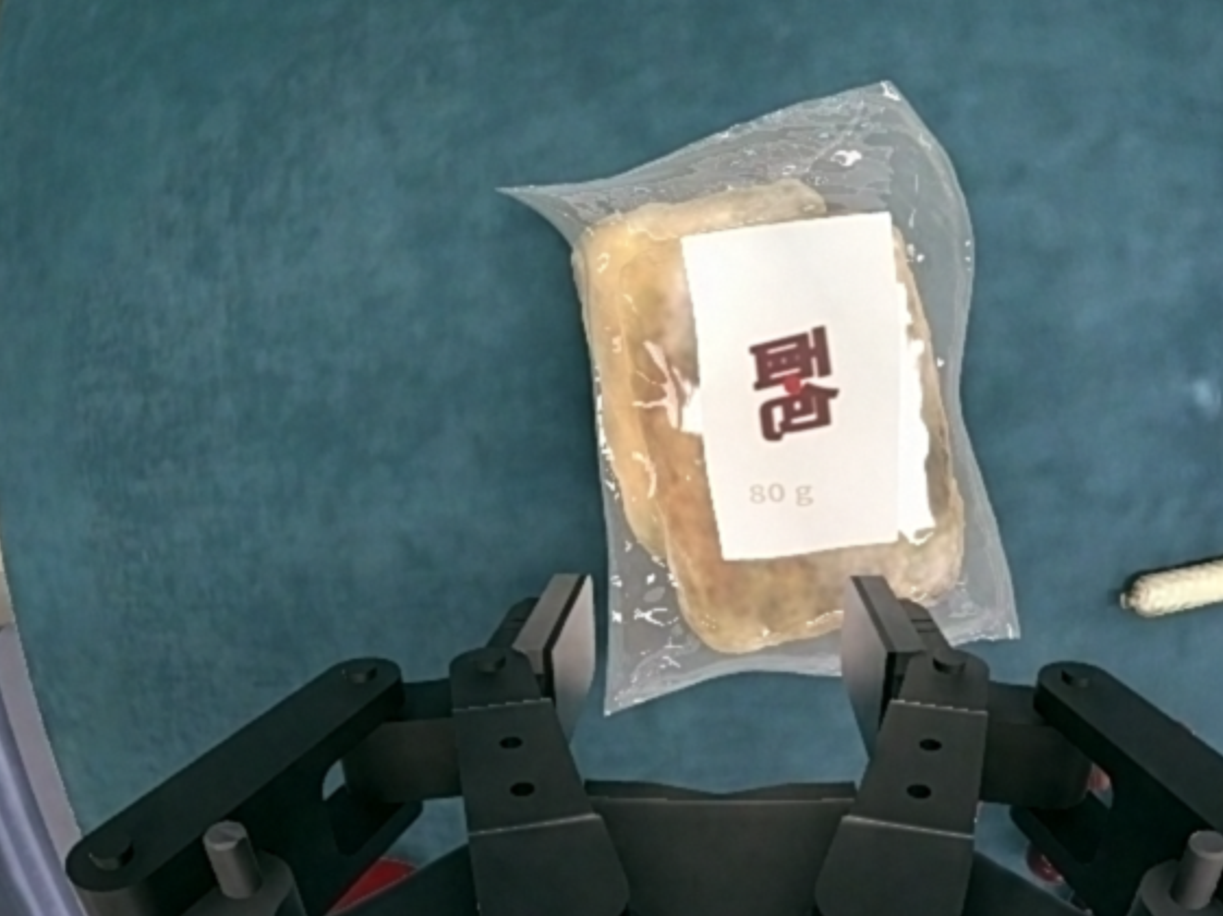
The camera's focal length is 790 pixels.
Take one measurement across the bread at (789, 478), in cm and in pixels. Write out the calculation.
Physical size ≈ 13.3 cm
Edge pixels: (718, 133), (830, 675)
Size in the image = √((830 - 718)² + (675 - 133)²) = 553 px
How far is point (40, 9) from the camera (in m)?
0.216
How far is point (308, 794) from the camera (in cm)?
8.5
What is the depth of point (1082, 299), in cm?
20.5
